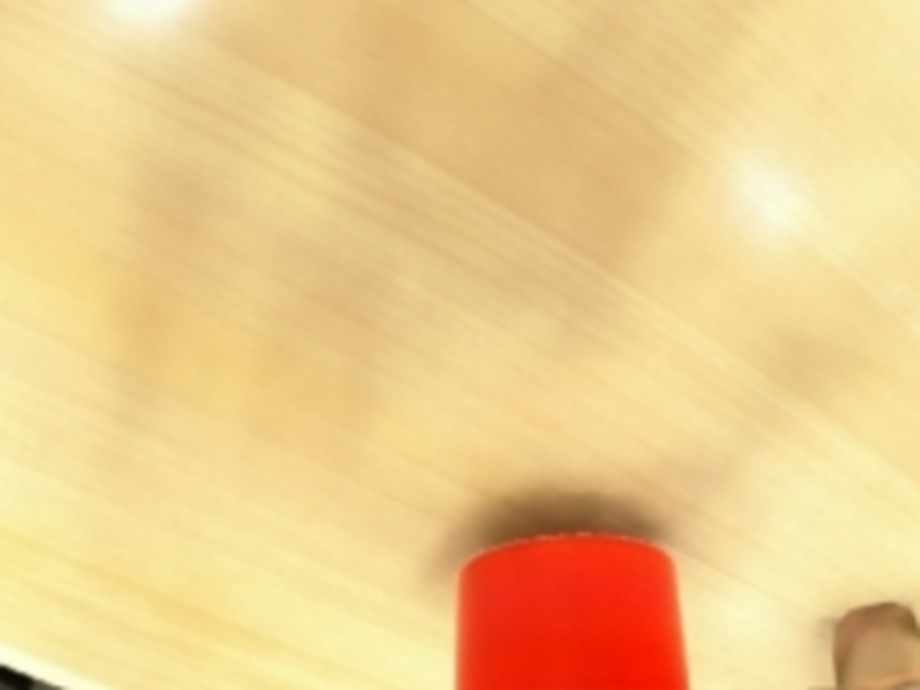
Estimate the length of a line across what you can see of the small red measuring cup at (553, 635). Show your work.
Actual span ~ 4.9 cm
Opposite edges: (454, 635), (684, 635)
Apparent span = 684 - 454 = 230 px
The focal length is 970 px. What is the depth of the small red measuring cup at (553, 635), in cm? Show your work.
Distance = focal length * actual span / apparent span = 970 * 4.9 / 230 = 20.7 cm
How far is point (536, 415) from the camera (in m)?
0.19
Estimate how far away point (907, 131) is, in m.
0.13
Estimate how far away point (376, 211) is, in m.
0.16
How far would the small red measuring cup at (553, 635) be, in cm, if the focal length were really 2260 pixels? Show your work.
Distance = focal length * actual span / apparent span = 2260 * 4.9 / 230 = 48.1 cm
